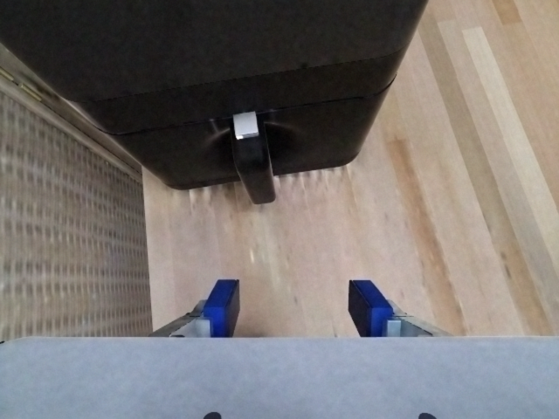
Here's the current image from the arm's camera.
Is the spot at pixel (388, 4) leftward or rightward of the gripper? right
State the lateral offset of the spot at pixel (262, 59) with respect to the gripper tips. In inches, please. 0.8 in left
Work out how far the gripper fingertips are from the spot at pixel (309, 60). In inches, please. approximately 6.4 in
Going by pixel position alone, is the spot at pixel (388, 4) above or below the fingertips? above
